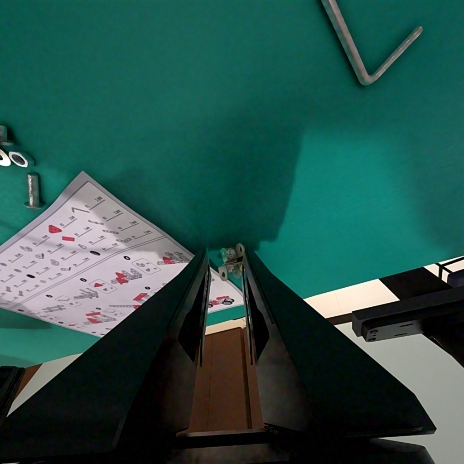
[request] How far are the gripper fingertips from the bent metal rod? Roughly is fine.
[reply] 11 cm.
[request] How far laterally do the gripper fingers have to travel to be aligned with the nut seen at column 16, row 154? Roughly is fine.
[reply] About 9 cm left, I think.
[request] is the gripper right of the bolt seen at column 34, row 182
Answer yes or no.
[reply] Yes
[request] In which lateral direction, left or right, does the spot at pixel column 26, row 322 sit relative to the gripper?
[reply] Going by the photo, left.
[request] Should the TCP slide left or right to align with the spot at pixel column 191, row 123?
[reply] Left.
[request] How deep is the spot at pixel column 191, row 123 relative to the fingertips, in the gripper's pointing direction? Roughly is fine.
[reply] 1 cm from the fingertips.
[request] What advance is still needed to bring the fingertips level with the spot at pixel column 263, row 3? Roughly is fine.
[reply] 1 cm or so.
